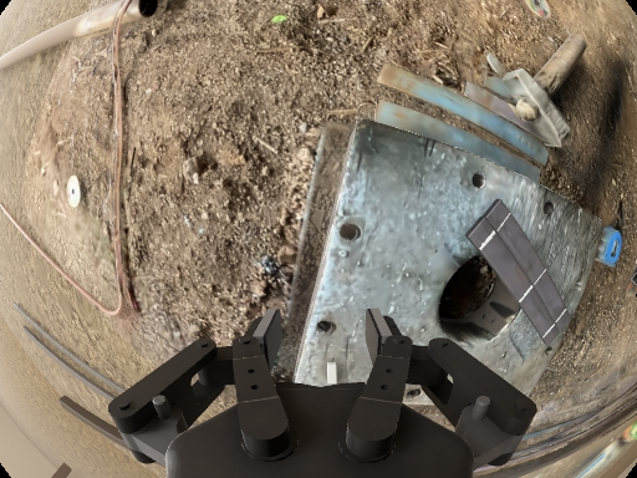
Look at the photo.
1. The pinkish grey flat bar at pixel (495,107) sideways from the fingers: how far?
right: 8.3 inches
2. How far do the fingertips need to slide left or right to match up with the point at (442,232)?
right: 4.2 inches
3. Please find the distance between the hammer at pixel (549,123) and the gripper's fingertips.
approx. 13.5 inches
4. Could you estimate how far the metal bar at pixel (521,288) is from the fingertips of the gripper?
approx. 8.8 inches
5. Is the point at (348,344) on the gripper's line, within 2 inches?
no
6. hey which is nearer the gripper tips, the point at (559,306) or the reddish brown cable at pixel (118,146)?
the point at (559,306)
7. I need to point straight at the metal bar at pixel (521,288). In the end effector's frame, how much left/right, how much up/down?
right: 8.2 inches, down: 0.4 inches
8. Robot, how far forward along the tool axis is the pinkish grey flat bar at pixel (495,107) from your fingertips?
approx. 5.3 inches
